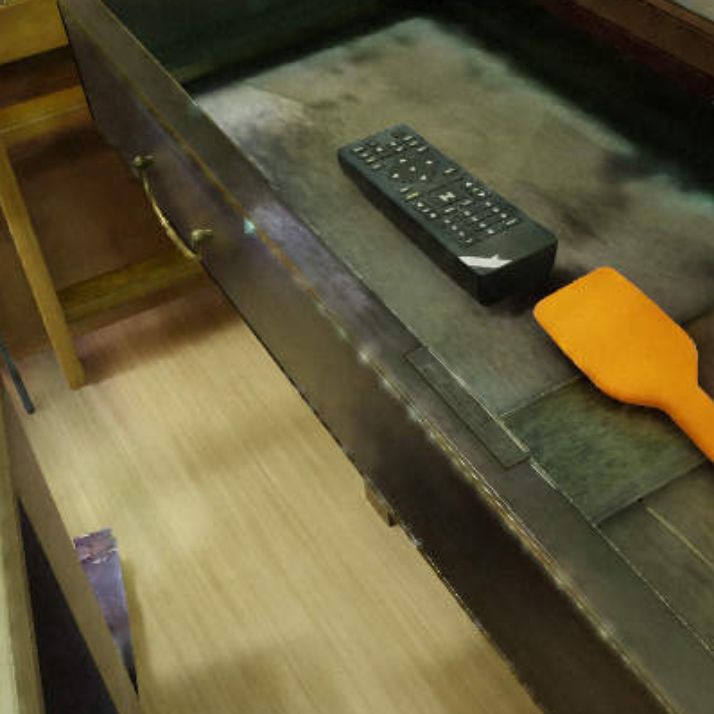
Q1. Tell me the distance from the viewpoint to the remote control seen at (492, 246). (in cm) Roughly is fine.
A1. 54 centimeters

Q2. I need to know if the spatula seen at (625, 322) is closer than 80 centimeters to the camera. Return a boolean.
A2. true

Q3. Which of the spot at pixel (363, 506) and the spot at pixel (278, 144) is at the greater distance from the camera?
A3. the spot at pixel (363, 506)

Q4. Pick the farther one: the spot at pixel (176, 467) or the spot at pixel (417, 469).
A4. the spot at pixel (176, 467)

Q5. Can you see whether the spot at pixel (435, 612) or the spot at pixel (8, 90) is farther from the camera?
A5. the spot at pixel (8, 90)

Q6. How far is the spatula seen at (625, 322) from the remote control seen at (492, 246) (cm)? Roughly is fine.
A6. 8 centimeters

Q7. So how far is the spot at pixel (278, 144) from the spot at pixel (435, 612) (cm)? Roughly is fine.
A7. 69 centimeters

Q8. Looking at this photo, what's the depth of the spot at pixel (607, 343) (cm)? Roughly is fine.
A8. 49 centimeters

